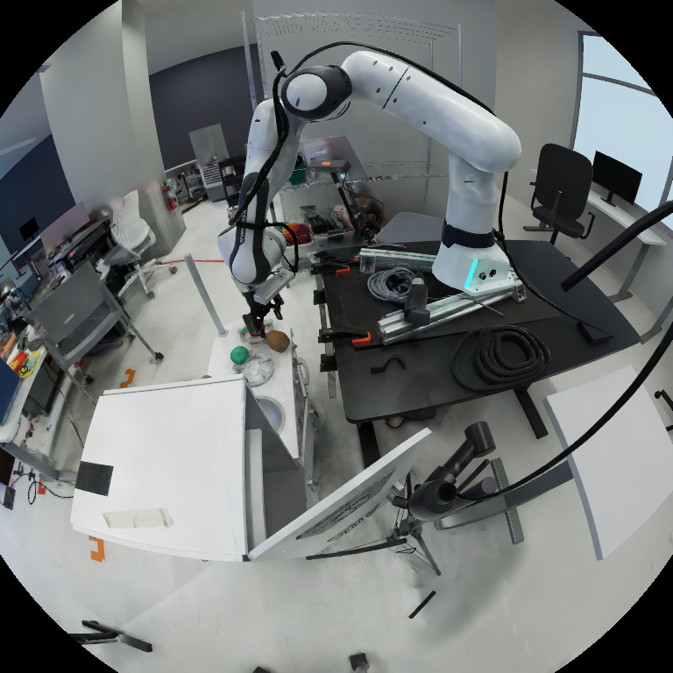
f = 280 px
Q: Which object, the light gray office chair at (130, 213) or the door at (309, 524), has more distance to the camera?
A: The more distant is the light gray office chair.
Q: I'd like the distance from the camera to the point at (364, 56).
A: Roughly 302 mm.
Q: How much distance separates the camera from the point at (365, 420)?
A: Depth: 468 mm.
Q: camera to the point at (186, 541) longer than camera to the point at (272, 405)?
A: no
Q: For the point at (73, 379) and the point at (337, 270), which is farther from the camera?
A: The point at (73, 379), it's more distant.
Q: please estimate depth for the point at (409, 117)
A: Approximately 380 mm.
